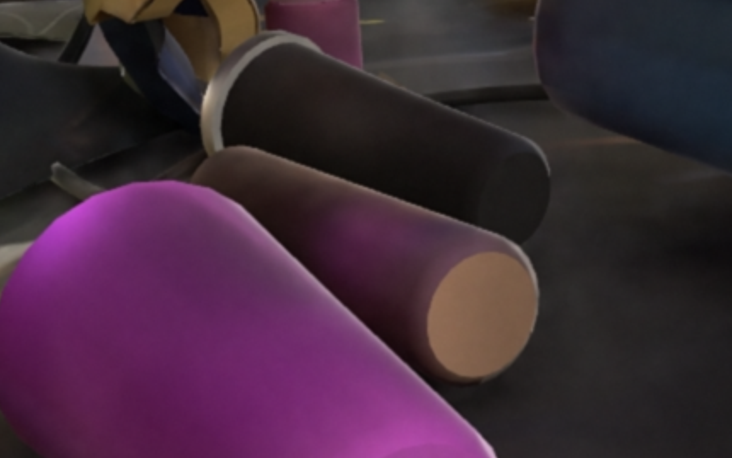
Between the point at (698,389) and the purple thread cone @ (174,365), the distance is 12.5 cm.
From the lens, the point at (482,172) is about 37.1 cm away.
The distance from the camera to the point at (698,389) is 30.8 cm.
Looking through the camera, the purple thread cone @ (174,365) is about 22.7 cm away.
